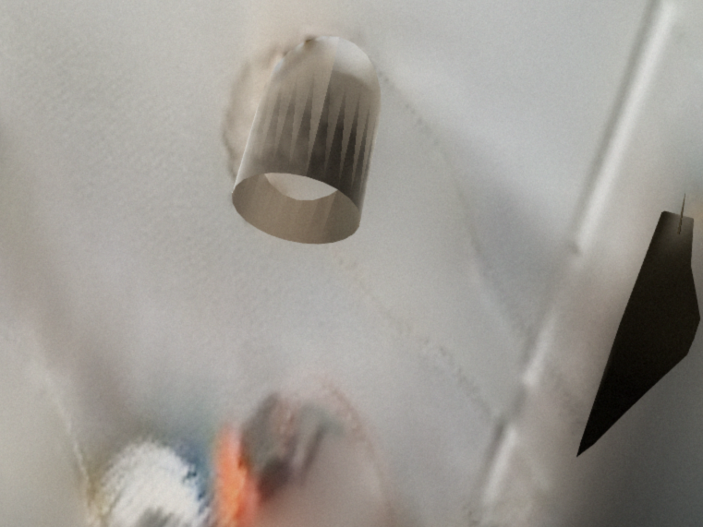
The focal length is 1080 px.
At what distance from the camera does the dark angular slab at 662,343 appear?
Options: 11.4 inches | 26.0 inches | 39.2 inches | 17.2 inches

17.2 inches

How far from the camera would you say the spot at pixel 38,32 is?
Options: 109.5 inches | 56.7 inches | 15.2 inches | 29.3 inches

15.2 inches

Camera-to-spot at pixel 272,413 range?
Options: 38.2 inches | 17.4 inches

17.4 inches

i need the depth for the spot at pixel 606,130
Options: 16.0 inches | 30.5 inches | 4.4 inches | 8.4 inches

16.0 inches

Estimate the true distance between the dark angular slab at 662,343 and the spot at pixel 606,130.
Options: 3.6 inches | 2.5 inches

3.6 inches

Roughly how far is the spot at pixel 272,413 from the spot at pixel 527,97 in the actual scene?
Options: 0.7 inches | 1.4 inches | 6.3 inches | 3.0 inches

6.3 inches

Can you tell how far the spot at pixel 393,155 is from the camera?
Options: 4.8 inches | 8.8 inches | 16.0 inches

16.0 inches

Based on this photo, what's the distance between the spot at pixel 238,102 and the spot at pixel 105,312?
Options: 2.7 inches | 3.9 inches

3.9 inches

